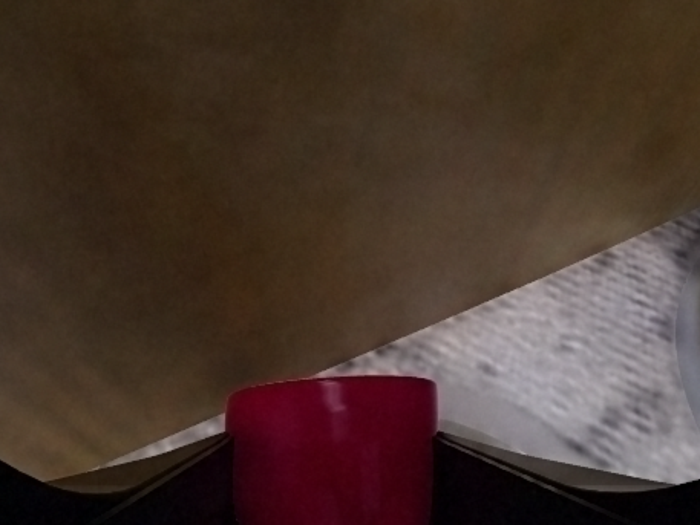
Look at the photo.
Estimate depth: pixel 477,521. about 0.088 m
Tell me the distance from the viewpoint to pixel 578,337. about 0.181 m
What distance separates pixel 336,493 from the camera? about 0.103 m
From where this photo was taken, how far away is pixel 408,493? about 0.107 m
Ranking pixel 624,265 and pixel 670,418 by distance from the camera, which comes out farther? pixel 624,265
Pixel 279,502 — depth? about 0.104 m
